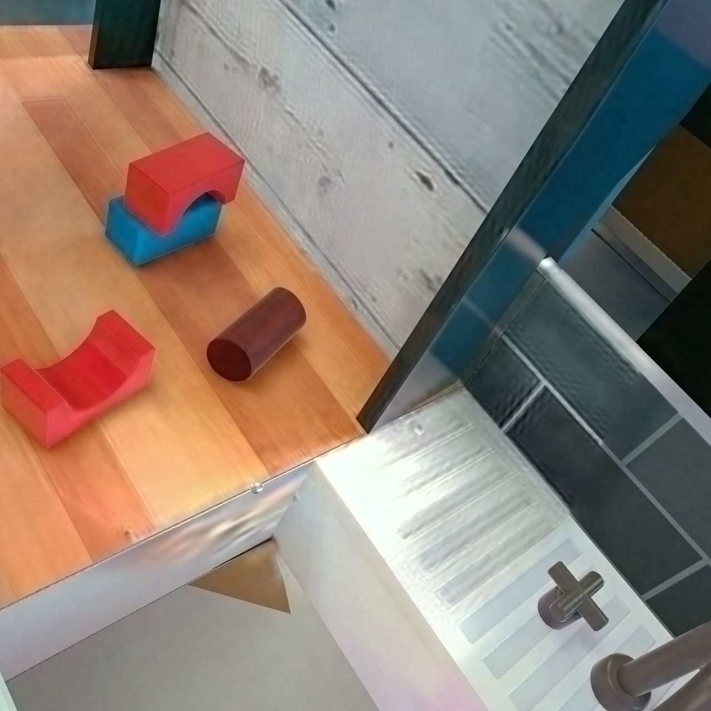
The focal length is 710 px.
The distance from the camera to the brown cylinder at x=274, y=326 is 373 mm.
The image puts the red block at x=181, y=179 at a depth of 370 mm.
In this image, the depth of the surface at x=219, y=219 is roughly 451 mm.
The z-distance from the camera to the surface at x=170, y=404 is 352 mm.
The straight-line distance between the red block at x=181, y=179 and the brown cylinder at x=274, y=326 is 91 mm.
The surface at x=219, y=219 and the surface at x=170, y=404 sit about 149 mm from each other.
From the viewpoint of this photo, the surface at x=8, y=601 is 271 mm away.
